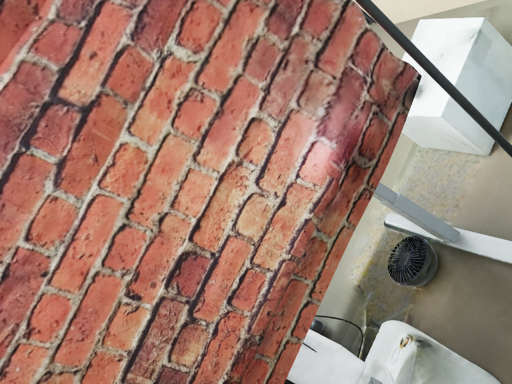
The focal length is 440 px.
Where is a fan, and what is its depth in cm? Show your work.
Position in the image: (407, 262)
Endpoints: (413, 235), (413, 286)
Span in the image = 286 - 235 = 51 px
Actual span ~ 20.5 cm
Depth = focal length * actual span / span in the image = 440 * 20.5 / 51 = 176.9 cm
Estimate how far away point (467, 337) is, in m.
1.507
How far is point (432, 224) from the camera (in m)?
1.587
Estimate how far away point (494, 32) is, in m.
1.671
